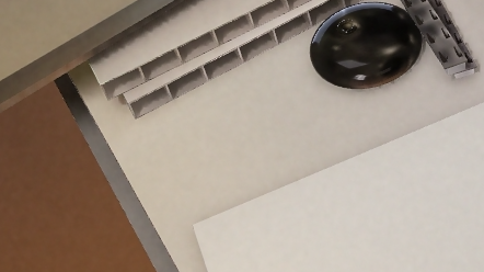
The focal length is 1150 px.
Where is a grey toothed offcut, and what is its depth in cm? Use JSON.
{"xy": [442, 41], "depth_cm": 82.9}
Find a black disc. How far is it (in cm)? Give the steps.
Pixel: (354, 49)
Edge pixels: (309, 45), (422, 45)
Apparent size = 422 - 309 = 113 px
True size ≈ 8.5 cm
Distance from the camera = focal length × true size / apparent size = 1150 × 8.5 / 113 = 86.5 cm
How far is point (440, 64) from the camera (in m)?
0.84
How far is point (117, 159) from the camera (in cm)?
83.4
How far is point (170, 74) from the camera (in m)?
0.86
